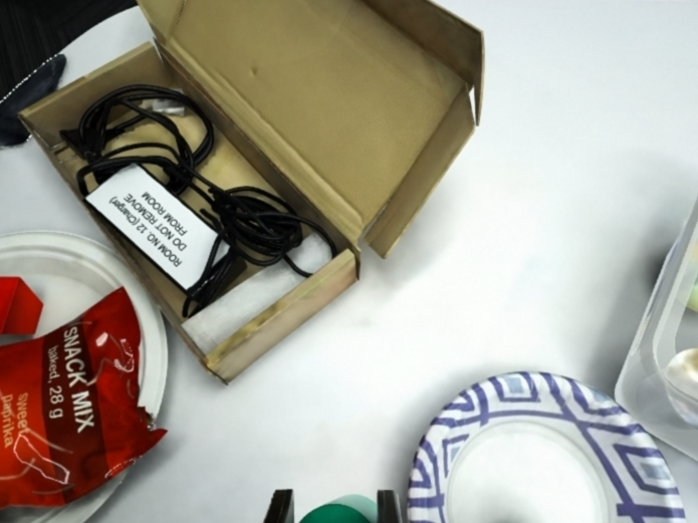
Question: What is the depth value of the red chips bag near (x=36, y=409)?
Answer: 0.280 m

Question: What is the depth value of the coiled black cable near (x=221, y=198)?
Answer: 0.358 m

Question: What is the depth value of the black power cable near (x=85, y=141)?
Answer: 0.396 m

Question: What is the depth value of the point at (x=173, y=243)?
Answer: 0.338 m

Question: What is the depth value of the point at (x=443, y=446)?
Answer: 0.277 m

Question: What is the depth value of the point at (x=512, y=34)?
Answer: 0.463 m

